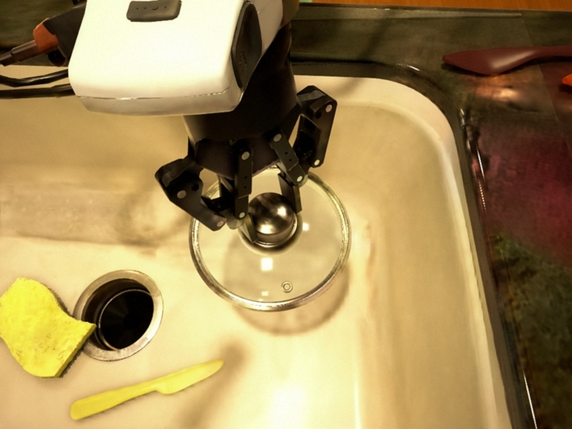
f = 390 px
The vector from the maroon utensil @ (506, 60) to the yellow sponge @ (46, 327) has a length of 57.2 cm.
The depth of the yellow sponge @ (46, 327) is 45.6 cm.
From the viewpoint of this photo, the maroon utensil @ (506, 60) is 36.3 cm away.
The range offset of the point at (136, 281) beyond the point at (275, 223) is 18.5 cm.
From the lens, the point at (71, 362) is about 46.1 cm away.
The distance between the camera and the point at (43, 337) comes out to 45.1 cm.
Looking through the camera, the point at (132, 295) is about 54.4 cm away.
